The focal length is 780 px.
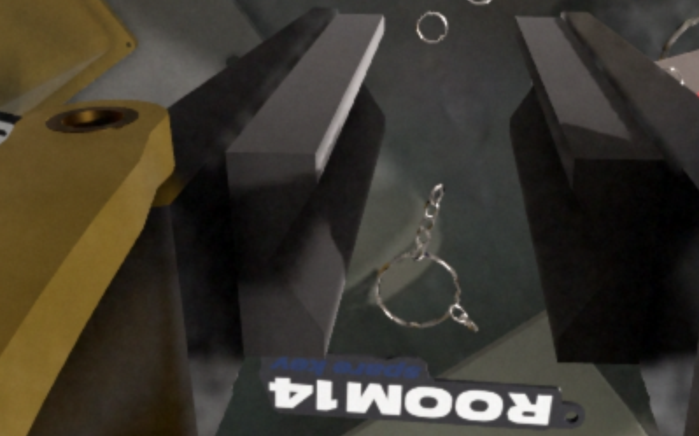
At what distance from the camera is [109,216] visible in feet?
0.140

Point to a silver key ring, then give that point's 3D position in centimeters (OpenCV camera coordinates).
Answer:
[458, 291], at (3.1, 2.1, 22.3)

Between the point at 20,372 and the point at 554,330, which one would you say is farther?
the point at 554,330

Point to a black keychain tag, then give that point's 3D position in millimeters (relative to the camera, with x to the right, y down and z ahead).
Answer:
(410,382), at (19, 50, 237)

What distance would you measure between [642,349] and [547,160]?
3.6 cm

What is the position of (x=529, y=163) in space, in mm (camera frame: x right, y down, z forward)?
(25, -7, 105)

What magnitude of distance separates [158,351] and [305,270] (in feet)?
0.067

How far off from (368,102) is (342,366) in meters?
0.127

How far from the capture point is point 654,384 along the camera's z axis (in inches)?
2.54

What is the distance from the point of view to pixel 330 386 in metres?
0.240

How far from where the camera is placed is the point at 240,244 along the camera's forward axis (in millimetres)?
69

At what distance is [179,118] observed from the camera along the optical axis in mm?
72

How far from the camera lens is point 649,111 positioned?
0.071m

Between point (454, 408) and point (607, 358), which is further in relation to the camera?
point (454, 408)

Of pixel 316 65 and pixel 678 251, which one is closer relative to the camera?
pixel 678 251

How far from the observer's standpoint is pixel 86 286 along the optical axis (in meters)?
0.039

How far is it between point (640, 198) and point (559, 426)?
0.191m

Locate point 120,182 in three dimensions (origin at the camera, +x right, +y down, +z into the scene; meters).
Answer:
(-0.013, -0.002, 0.045)

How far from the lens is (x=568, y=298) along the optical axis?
0.072 m
